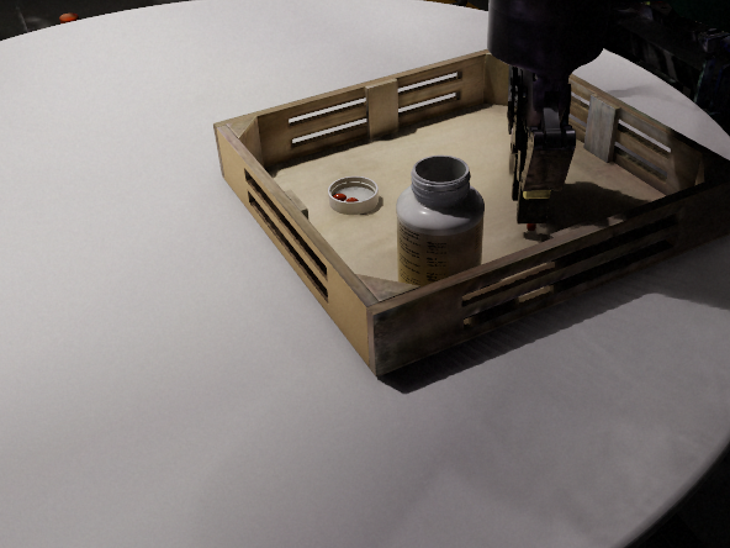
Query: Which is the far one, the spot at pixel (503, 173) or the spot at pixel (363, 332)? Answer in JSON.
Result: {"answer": "spot at pixel (503, 173)"}
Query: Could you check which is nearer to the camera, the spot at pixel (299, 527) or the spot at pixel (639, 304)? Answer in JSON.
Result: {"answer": "spot at pixel (299, 527)"}
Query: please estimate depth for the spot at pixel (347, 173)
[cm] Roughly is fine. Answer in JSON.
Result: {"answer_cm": 70}
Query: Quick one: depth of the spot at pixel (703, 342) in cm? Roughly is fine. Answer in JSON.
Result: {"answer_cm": 52}
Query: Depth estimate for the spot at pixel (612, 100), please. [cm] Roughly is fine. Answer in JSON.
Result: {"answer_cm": 67}
